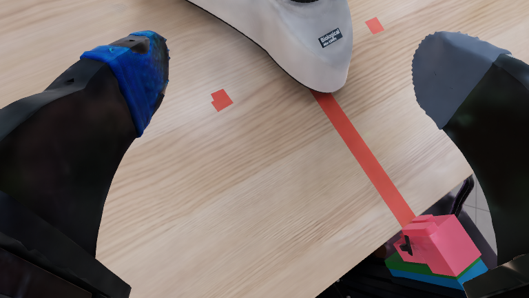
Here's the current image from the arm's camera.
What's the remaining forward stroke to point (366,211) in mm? Approx. 26 mm
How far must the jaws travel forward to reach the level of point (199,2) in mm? Approx. 209 mm
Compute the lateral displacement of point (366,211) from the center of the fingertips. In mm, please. 94 mm to the right
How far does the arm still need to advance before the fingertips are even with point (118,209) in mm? Approx. 15 mm
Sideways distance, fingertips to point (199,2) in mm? 74 mm to the left
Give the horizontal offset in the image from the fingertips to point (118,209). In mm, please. 139 mm to the left
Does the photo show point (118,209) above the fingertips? No
